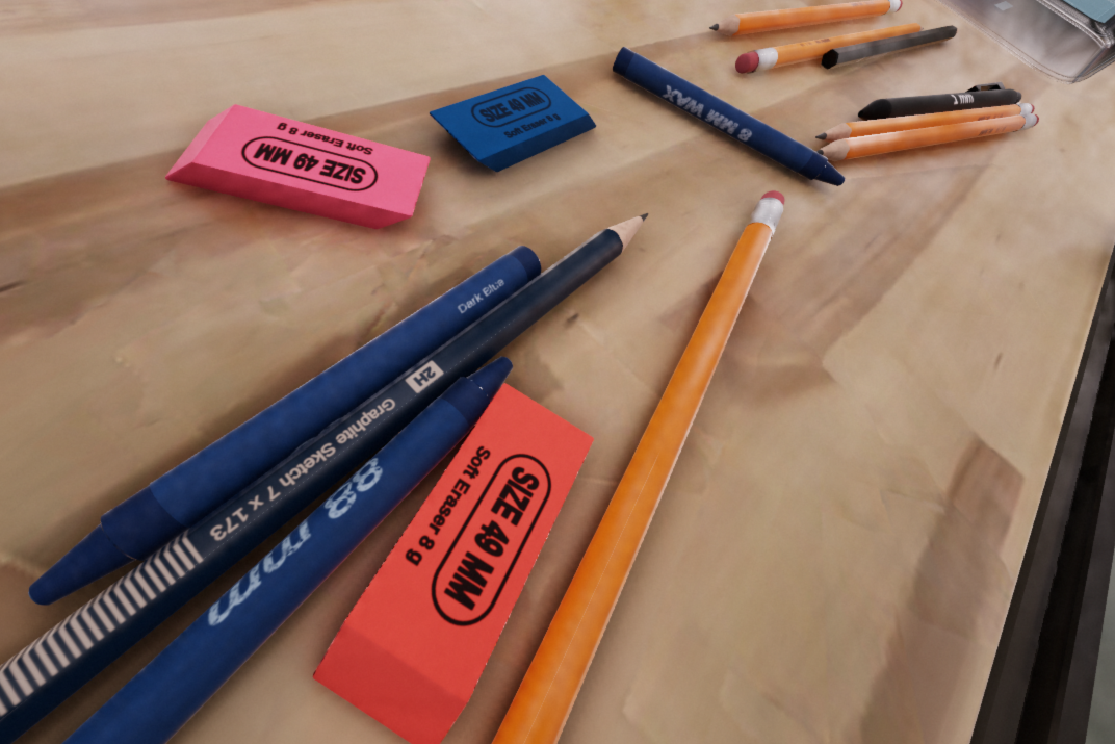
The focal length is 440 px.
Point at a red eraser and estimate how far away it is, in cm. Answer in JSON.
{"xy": [503, 472], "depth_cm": 7.2}
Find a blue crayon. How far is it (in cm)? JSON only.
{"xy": [149, 530], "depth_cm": 5.6}
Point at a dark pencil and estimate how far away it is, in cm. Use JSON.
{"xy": [52, 657], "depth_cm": 4.9}
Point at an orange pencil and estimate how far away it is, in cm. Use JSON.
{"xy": [542, 709], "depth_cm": 5.8}
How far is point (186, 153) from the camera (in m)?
0.090
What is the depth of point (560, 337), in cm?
9.6
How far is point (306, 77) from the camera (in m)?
0.114
